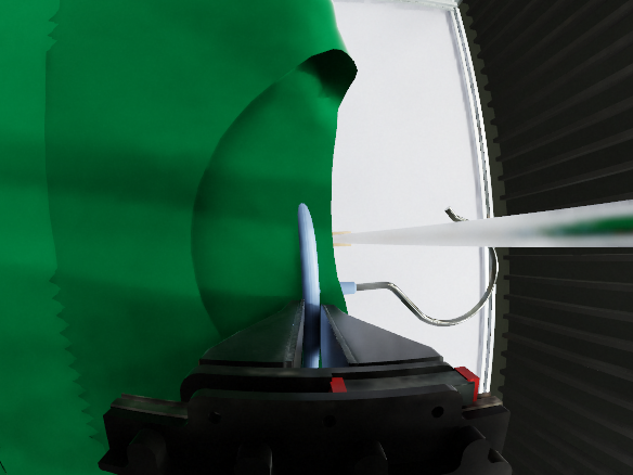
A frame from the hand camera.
Measure how far the light blue hanger at [309, 231] and pixel [2, 361] are from each other. Give it in inches. Leave out the unit. 6.2
Distance from camera: which is greater, the light blue hanger at [309, 231] or pixel [132, 72]? light blue hanger at [309, 231]
Determine whether pixel [25, 216] is positioned farther from the camera than pixel [482, 457]. Reply YES or NO. YES
